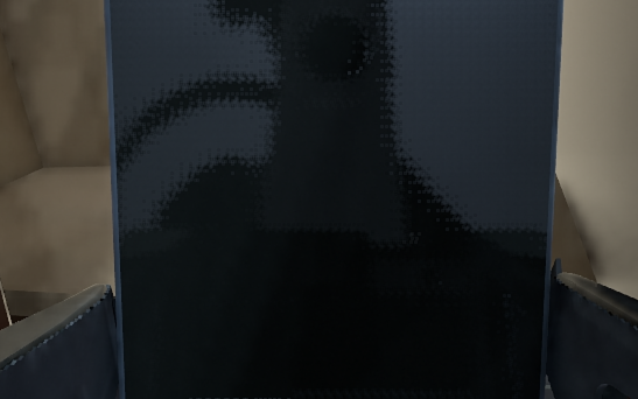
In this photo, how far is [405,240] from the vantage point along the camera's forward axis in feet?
0.271

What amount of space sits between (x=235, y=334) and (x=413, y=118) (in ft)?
0.141

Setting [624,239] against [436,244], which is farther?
[624,239]

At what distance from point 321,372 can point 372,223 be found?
0.025 m

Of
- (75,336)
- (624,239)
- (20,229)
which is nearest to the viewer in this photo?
(75,336)

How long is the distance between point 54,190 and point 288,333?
239 millimetres

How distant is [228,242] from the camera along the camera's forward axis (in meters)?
0.083

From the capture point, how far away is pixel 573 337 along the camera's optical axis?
81mm

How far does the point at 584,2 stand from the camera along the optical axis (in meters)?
0.164

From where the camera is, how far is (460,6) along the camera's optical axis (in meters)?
0.079

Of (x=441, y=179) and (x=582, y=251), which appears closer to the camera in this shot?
(x=441, y=179)

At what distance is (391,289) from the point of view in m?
0.083

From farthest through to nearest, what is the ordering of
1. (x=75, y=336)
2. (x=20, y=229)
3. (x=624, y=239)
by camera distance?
(x=20, y=229)
(x=624, y=239)
(x=75, y=336)

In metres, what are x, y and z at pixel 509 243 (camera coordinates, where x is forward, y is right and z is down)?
(0.083, 0.029, 0.007)

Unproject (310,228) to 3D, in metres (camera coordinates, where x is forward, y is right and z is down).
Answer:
(0.082, -0.001, 0.004)

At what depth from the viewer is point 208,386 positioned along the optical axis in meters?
0.085

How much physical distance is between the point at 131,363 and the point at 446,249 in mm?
52

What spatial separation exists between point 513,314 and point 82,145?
0.950ft

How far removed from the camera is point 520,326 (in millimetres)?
84

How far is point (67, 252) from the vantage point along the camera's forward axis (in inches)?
8.02

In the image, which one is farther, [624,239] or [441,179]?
[624,239]

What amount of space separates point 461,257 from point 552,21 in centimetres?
3.7

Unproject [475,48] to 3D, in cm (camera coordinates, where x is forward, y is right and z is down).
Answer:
(8.0, 2.3, -2.2)
